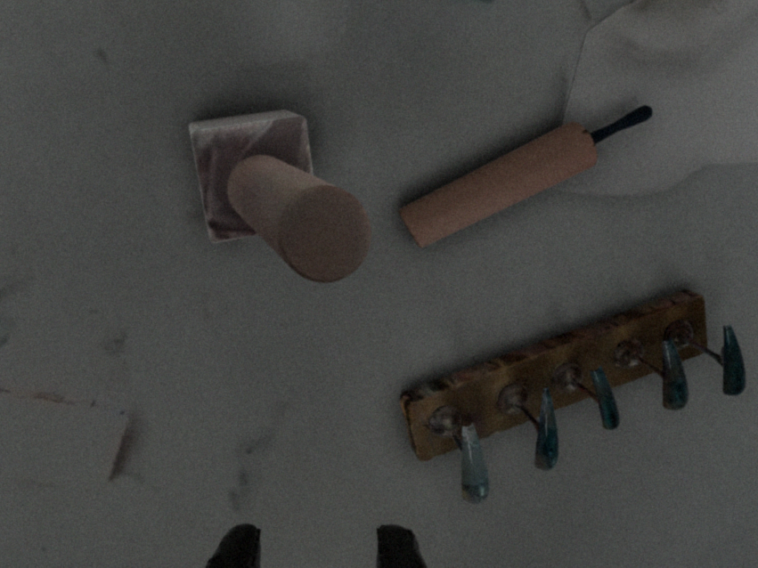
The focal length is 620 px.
1. vertical offset of the peach handled nail polish brush at (472,195) from the tool axis in the gripper's own frame?
In the wrist view, the vertical jog that puts the tool tip in line with the peach handled nail polish brush at (472,195) is 0.017 metres up.
2. To aim straight at the point at (693,5), how far up or down in the end effector's frame should the gripper travel?
In the gripper's frame, the point at (693,5) sits relative to its pointing line, up or down, at 0.065 metres up.
3. Which way is the peach handled nail polish brush at (472,195), left or right of the gripper jaws?
To line up with the peach handled nail polish brush at (472,195), the gripper must shift right.
4. Give the horizontal offset in the image from the fingertips to the wooden strip at (509,392).
Compared with the fingertips, the wooden strip at (509,392) sits off to the side by 0.060 metres right.
5. whats the distance to the point at (664,313) from the gripper fingers
The point at (664,313) sits 0.169 metres from the gripper's fingertips.
